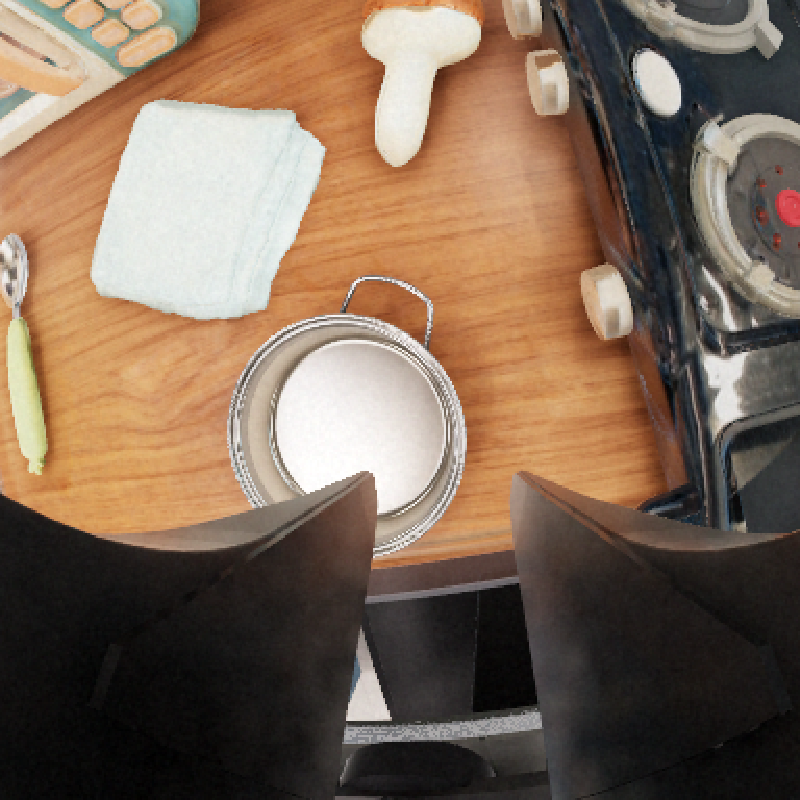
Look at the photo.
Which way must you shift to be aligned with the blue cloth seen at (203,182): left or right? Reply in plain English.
Left.
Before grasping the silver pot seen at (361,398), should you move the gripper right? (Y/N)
N
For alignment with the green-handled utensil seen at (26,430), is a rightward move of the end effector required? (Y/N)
N
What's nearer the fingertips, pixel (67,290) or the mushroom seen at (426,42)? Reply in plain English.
The mushroom seen at (426,42).
